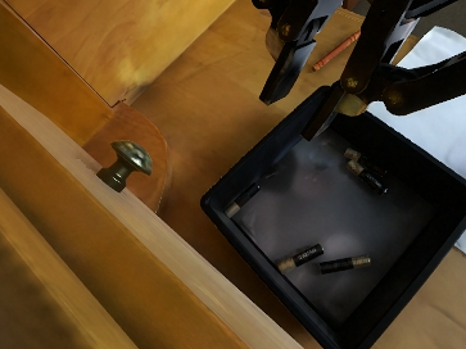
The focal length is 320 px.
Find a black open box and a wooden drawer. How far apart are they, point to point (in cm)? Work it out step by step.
Black open box: at (426, 229), depth ~ 28.5 cm
Wooden drawer: at (155, 295), depth ~ 7.3 cm
Gap in the image plane ~ 17.9 cm
Depth gap = 28.5 - 7.3 = 21.2 cm
Straight-line distance = sqrt(gap in the image plane**2 + depth gap**2) = sqrt(17.9**2 + 21.2**2) = 27.7 cm
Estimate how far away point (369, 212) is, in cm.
29.9
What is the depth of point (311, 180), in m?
0.32
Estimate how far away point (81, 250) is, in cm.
8.1
